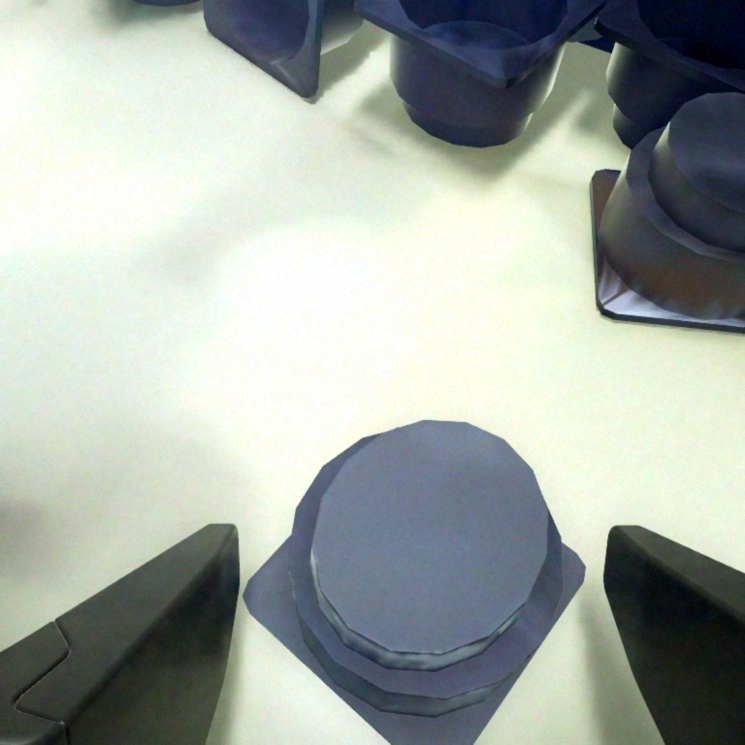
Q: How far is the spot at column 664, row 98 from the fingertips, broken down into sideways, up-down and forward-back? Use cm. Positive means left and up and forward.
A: (-5.9, 7.0, 7.5)
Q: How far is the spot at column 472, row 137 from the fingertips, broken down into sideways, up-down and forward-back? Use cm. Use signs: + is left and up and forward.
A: (-1.9, 6.2, 8.9)
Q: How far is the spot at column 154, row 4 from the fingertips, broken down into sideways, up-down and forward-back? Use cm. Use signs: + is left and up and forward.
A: (6.6, 10.0, 13.3)
